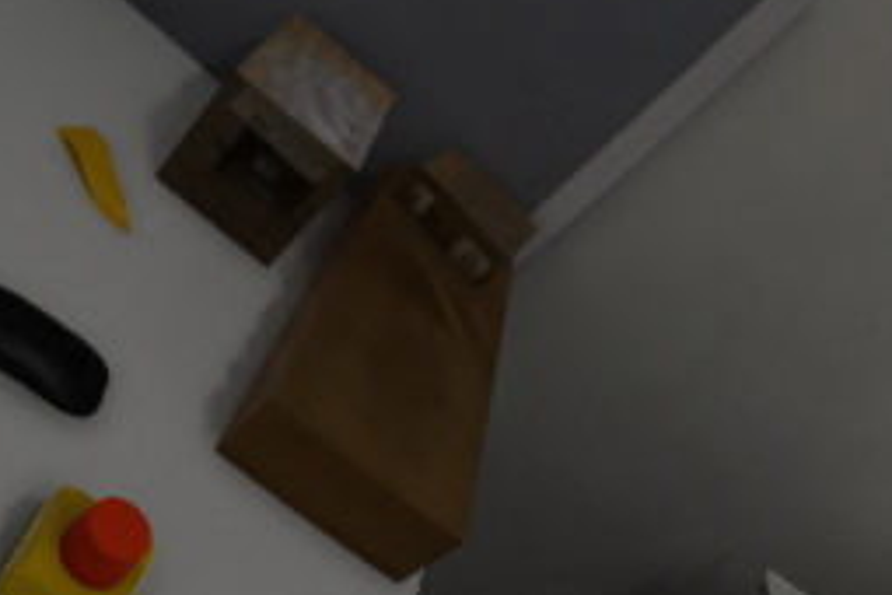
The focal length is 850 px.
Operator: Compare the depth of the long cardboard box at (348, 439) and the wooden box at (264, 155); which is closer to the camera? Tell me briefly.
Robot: The long cardboard box.
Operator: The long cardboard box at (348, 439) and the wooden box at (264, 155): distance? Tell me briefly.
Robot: Approximately 0.270 m.
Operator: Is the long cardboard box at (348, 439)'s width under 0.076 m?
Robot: No
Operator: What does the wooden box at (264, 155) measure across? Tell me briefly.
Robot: Maybe 0.134 m.
